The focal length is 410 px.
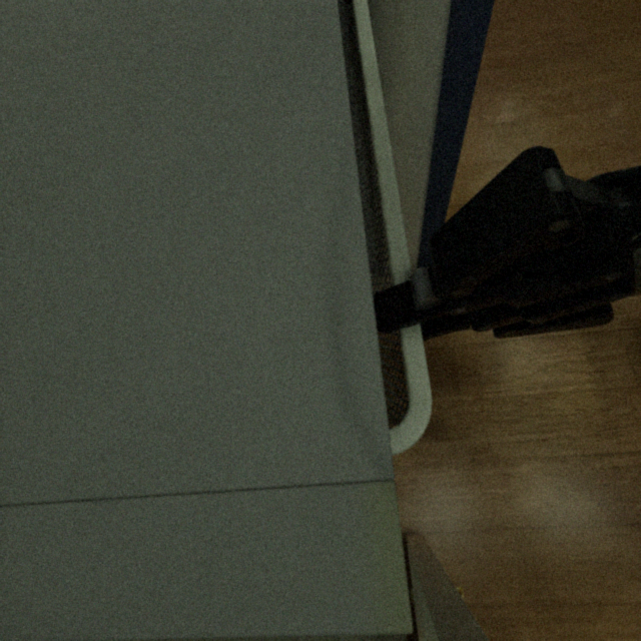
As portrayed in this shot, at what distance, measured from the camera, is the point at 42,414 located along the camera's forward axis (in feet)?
0.50

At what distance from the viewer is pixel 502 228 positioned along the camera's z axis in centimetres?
13.9

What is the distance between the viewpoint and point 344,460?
0.13 meters

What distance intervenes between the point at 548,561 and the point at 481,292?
91.2 cm

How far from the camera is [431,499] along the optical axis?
0.90 meters

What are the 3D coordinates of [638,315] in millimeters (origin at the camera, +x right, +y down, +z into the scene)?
(759, -11, 980)

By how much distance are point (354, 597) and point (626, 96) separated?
160.1 cm

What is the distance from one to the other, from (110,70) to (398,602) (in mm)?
274

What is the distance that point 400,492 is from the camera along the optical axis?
0.92 metres

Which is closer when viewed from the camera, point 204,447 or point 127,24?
point 204,447

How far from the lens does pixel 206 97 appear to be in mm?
202

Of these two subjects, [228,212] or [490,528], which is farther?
[490,528]

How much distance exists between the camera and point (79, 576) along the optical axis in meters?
0.13

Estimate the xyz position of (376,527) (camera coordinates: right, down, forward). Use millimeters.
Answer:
(16, 61, 122)

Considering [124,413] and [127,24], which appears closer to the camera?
[124,413]

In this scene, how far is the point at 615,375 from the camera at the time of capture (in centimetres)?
93.9

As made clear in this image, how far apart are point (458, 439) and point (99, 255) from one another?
36.15 inches
